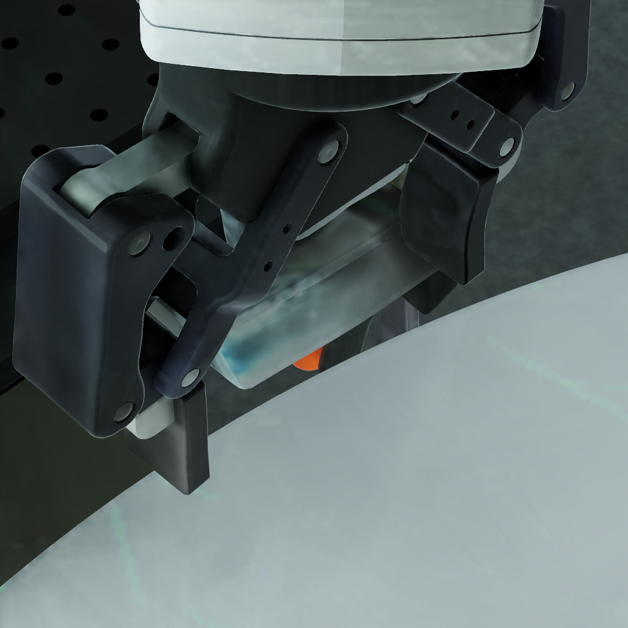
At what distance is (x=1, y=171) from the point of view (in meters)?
0.832

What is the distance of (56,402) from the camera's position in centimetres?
50.6

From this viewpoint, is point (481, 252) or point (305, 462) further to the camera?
point (305, 462)

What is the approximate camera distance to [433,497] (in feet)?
2.694

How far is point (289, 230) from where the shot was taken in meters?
0.507

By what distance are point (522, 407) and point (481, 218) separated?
27.1 cm

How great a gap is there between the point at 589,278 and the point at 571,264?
1019 millimetres

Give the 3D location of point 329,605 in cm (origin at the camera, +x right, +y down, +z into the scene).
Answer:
(0.5, 9.4, 79.4)

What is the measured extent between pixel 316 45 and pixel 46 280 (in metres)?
0.120

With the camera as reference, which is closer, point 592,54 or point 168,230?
point 168,230

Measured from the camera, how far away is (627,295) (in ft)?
2.877

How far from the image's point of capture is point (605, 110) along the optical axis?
2.011 m

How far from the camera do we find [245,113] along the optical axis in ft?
1.566

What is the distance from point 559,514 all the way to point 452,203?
0.841 ft

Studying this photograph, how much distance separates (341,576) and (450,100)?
1.009 ft

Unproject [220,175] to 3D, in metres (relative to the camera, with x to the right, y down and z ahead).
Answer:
(-0.018, -0.027, 0.484)

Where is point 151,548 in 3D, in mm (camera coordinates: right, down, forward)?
(-54, 77, 813)

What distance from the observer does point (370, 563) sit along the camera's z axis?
804 millimetres

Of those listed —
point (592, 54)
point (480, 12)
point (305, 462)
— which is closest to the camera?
point (480, 12)

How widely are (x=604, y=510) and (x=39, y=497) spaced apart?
0.235 metres

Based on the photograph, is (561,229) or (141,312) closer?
(141,312)

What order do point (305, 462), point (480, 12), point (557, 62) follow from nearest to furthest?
point (480, 12) → point (557, 62) → point (305, 462)

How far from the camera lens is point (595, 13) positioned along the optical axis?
6.859 feet
